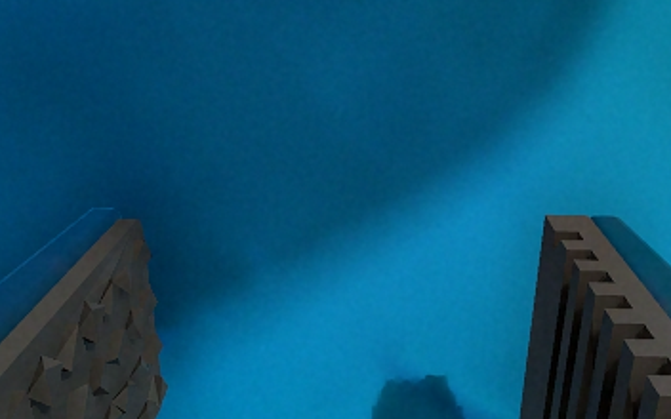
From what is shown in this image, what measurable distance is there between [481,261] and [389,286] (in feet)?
0.042

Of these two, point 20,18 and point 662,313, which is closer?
point 662,313

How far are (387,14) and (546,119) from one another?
0.028m

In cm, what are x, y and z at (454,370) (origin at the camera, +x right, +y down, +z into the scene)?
(1.6, 2.1, 8.7)

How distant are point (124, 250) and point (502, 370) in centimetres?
5.2

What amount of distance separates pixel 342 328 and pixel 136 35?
49 millimetres

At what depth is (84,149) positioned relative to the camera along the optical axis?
92 millimetres

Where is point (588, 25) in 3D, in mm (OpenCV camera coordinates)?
(39, -28, 104)

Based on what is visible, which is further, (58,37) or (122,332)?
(58,37)

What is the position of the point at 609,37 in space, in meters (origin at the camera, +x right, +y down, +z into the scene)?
(0.042, -0.026, 0.104)

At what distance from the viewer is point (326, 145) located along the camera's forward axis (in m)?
0.094

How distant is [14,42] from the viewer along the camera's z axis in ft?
0.307

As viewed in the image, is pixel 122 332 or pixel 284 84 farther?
pixel 284 84

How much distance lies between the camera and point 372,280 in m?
0.090

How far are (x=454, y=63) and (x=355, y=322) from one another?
0.040 metres

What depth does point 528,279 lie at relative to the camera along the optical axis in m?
0.091

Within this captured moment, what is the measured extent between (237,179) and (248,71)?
1.5cm

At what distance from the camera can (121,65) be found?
0.093 meters

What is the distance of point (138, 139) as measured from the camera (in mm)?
92

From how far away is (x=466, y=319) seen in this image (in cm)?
8.9

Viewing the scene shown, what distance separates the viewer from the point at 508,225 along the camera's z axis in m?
0.093
